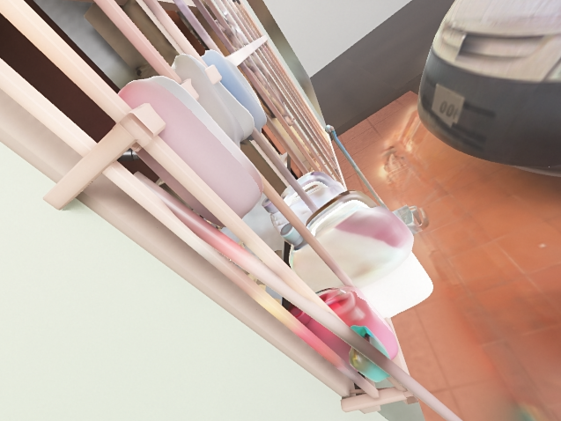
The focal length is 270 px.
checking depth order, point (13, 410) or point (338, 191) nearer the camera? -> point (13, 410)
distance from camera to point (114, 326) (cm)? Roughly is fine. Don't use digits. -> twenty-three centimetres
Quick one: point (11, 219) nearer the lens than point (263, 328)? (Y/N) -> Y
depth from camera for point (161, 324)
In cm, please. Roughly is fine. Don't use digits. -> twenty-seven centimetres
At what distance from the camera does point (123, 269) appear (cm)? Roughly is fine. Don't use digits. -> twenty-six centimetres
